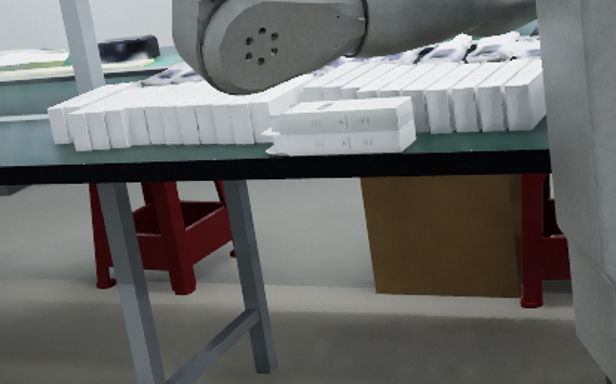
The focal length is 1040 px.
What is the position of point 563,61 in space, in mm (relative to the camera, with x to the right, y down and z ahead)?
(230, -118, 943)

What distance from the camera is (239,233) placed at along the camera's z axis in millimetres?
2399

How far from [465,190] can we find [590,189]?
1748mm

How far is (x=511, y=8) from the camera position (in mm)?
1089

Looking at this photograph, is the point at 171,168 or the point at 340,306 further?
the point at 340,306

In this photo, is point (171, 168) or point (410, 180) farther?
point (410, 180)

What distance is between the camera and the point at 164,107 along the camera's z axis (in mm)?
1559

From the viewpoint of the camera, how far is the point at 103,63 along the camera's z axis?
2.533 meters

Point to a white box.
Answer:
(330, 111)

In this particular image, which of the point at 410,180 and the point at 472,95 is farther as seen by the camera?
the point at 410,180

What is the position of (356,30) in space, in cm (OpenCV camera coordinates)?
(4.8, -15.7, 101.1)

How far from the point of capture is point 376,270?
2.848 metres

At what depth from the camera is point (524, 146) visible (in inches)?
50.24

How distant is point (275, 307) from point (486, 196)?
66.4 cm

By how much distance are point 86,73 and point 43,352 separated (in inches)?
46.78

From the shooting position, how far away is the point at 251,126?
1493mm

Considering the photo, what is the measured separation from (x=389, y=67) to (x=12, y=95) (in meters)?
1.123

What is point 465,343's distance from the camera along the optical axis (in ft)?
8.196
